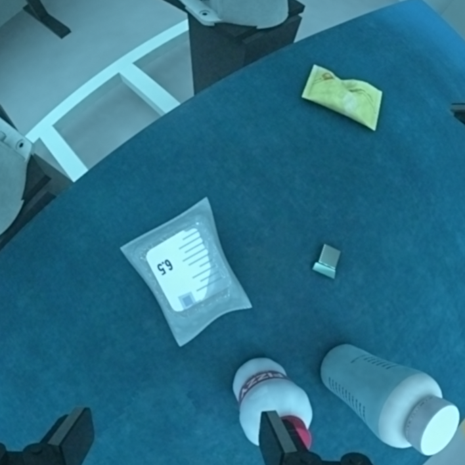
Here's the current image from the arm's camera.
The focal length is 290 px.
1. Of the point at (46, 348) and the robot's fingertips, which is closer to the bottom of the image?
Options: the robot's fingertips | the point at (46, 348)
the robot's fingertips
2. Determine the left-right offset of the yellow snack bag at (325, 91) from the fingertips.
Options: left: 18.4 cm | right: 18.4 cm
right: 18.4 cm
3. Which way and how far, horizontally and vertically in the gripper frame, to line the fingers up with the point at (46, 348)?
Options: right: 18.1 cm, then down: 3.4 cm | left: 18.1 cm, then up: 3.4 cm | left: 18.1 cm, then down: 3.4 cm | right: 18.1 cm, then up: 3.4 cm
left: 18.1 cm, then down: 3.4 cm
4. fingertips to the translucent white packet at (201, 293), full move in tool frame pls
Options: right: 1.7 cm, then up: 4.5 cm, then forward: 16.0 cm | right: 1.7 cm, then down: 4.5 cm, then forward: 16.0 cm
right: 1.7 cm, then up: 4.5 cm, then forward: 16.0 cm
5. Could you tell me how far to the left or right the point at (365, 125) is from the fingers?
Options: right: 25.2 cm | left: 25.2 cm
right: 25.2 cm
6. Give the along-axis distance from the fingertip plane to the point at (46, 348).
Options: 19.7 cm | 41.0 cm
19.7 cm
